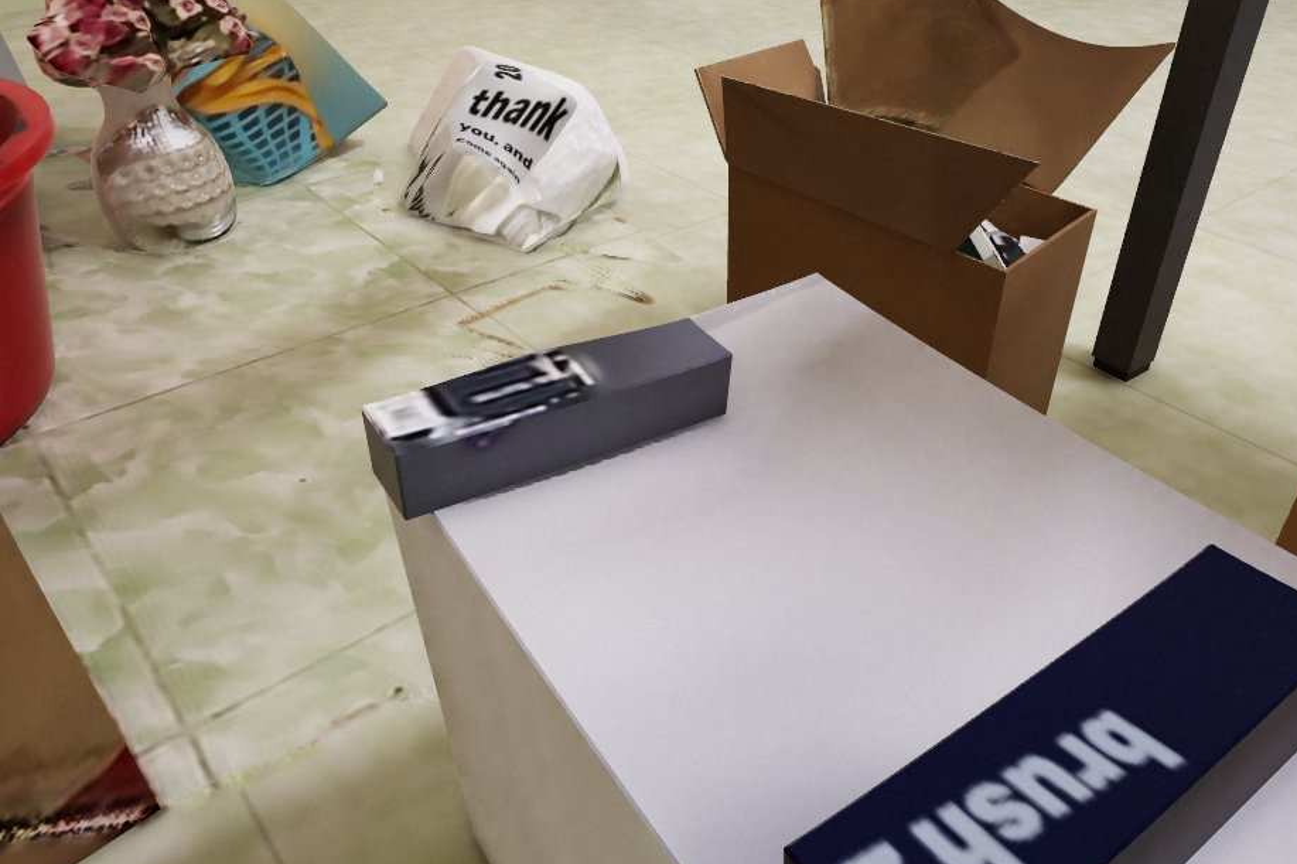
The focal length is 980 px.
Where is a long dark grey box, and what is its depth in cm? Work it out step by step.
Location: (672, 364)
Edges: (372, 467), (732, 354)
Span in pixels = √((732 - 372)² + (467 - 354)²) = 377 px
Actual span ≈ 13.7 cm
Depth = focal length · actual span / span in pixels = 980 · 13.7 / 377 = 35.6 cm
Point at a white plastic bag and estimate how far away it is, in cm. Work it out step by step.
Location: (478, 127)
Edges: (495, 234), (548, 71)
Span in pixels = √((548 - 495)² + (234 - 71)²) = 171 px
Actual span ≈ 20.3 cm
Depth = focal length · actual span / span in pixels = 980 · 20.3 / 171 = 116.3 cm
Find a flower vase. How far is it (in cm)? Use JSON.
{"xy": [152, 140], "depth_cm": 109.4}
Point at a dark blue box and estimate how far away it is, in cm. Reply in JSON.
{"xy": [1112, 805], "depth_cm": 20.3}
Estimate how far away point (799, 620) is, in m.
0.31
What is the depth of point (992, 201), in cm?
61.6
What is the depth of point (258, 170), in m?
1.30
